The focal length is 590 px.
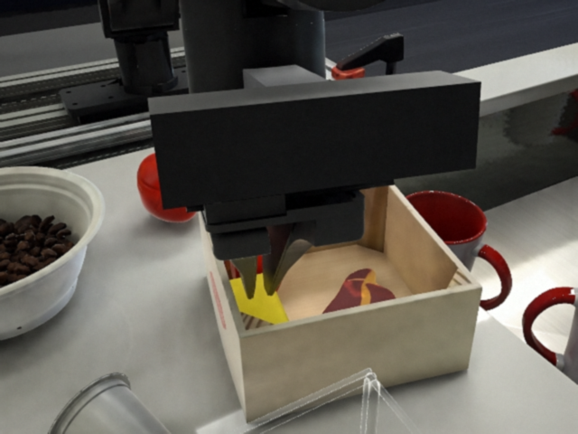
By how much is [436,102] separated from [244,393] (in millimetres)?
197

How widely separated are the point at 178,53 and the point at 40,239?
496 mm

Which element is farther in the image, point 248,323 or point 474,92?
point 248,323

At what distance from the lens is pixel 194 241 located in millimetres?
456

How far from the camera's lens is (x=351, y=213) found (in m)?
0.221

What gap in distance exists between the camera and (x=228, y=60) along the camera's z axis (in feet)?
0.711

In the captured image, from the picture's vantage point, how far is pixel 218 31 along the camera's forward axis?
0.214 meters

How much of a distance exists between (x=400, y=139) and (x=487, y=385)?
0.732 feet

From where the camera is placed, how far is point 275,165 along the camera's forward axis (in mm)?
158

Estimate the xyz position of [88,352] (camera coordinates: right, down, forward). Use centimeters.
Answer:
(-12.3, 8.3, 36.2)

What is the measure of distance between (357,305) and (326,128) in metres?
0.230

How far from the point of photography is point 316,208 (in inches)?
8.54

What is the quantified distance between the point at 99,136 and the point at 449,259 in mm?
424

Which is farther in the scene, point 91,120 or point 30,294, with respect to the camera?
point 91,120

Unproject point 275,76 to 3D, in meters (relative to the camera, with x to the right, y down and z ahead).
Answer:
(-0.005, -0.047, 0.196)

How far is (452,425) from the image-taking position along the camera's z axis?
1.030 ft

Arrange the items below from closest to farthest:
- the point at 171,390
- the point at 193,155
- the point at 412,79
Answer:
the point at 193,155
the point at 412,79
the point at 171,390

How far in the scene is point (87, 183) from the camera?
41.6 cm

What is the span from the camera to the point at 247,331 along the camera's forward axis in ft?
0.942

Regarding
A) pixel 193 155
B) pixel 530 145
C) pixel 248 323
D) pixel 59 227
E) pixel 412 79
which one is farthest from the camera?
pixel 530 145

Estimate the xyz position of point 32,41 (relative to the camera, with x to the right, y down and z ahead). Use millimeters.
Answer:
(-447, -306, 1033)

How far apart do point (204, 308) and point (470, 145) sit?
0.856 ft

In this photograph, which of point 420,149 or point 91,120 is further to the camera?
point 91,120
